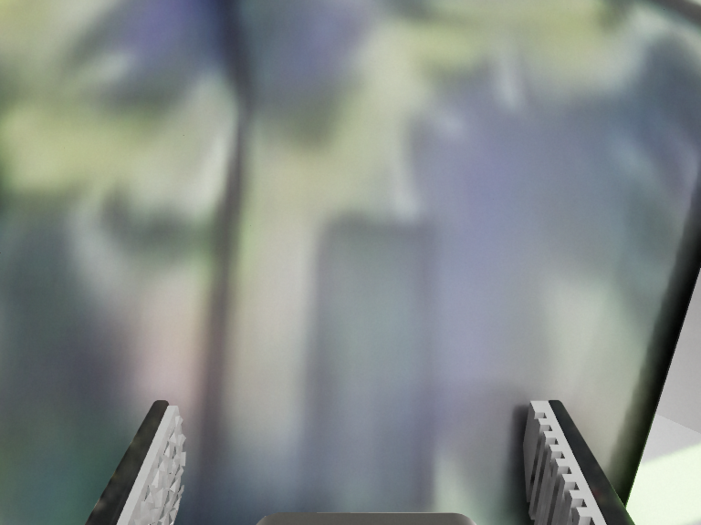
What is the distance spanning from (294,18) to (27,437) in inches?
5.22

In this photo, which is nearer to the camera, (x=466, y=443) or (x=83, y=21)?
(x=466, y=443)

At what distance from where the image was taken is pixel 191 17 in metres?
0.177

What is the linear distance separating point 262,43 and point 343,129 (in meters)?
0.038

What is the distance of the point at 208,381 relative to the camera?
140mm

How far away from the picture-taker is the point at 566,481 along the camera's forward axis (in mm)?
111

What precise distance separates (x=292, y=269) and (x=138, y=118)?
2.47 inches

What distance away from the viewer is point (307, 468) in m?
0.136

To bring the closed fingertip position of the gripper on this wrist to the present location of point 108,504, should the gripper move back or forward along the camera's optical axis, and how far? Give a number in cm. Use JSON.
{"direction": "back", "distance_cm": 3.2}

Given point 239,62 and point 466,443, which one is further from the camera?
point 239,62

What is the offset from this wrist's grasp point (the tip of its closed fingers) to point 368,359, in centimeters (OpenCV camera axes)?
(0.3, -1.9, 0.4)

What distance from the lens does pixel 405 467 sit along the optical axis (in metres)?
0.137

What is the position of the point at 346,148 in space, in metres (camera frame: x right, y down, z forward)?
(-0.001, -0.031, 0.159)

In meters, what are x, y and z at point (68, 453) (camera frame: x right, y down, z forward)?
(-0.065, 0.044, 0.136)

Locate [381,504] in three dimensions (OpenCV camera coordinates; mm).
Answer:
(7, 56, 135)

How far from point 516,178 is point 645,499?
82 mm

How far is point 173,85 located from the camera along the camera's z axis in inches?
6.58

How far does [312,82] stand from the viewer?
166mm

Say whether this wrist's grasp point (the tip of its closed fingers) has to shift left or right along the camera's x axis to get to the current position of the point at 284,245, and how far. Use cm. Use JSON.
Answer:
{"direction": "left", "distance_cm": 1.9}

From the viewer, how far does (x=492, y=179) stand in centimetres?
15.7

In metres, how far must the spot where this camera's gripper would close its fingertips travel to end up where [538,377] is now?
0.046

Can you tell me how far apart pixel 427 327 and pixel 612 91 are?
0.090 m

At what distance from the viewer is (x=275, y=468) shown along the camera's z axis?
0.136 m

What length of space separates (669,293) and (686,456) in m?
0.041

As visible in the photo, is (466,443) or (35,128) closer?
(466,443)
